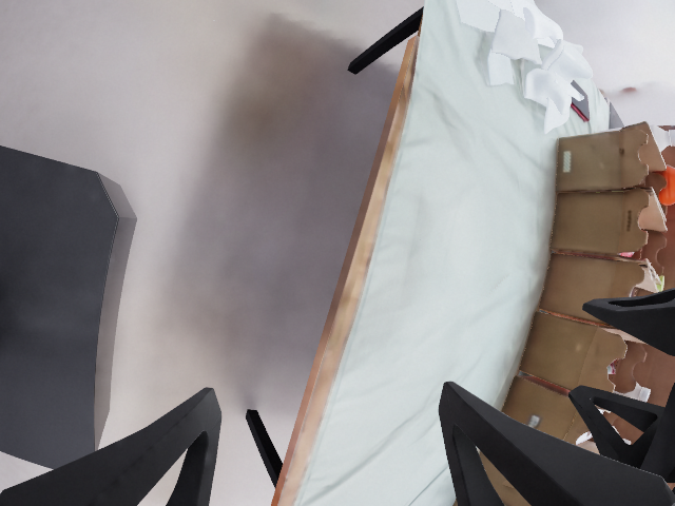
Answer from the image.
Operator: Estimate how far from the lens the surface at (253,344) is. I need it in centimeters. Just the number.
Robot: 83.6
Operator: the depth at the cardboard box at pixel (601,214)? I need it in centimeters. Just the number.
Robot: 44.3
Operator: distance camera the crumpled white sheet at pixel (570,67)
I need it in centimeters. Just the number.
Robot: 42.2
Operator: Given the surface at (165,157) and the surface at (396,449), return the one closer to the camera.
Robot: surface at (396,449)
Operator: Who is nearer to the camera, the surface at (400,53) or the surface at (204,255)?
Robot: surface at (204,255)
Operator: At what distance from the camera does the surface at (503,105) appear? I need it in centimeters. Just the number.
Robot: 45.1
